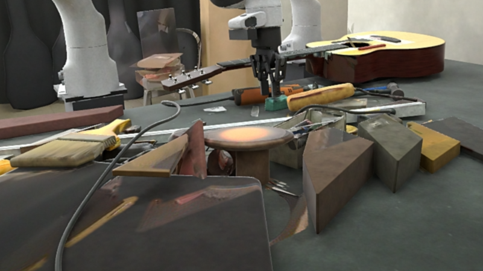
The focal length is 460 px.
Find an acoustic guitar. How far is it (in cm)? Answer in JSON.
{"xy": [406, 61], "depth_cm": 139.3}
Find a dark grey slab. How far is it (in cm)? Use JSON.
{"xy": [469, 138], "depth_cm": 89.4}
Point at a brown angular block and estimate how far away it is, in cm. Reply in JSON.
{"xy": [334, 156], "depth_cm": 71.0}
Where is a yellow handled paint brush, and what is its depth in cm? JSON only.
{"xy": [79, 149], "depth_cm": 74.6}
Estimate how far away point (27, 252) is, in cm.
50.1
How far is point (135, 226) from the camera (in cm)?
54.9
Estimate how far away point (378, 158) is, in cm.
75.6
